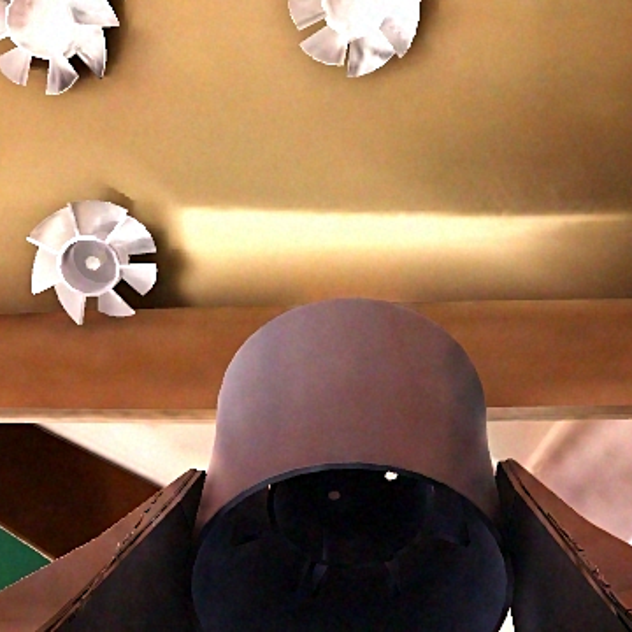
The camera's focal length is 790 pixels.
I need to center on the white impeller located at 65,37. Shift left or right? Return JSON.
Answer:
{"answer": "left"}
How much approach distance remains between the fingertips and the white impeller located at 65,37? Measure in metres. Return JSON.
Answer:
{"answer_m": 0.178}
